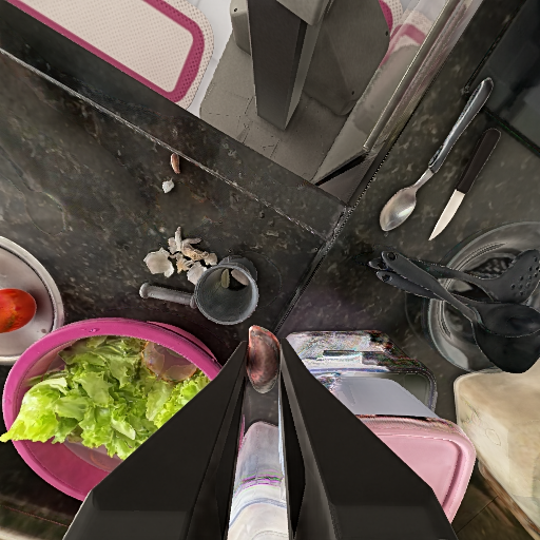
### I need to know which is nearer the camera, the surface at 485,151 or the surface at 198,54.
The surface at 485,151

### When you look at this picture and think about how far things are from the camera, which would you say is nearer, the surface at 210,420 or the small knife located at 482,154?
The surface at 210,420

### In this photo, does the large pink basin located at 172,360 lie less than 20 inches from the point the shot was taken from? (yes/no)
Yes

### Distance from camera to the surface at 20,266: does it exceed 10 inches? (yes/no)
Yes

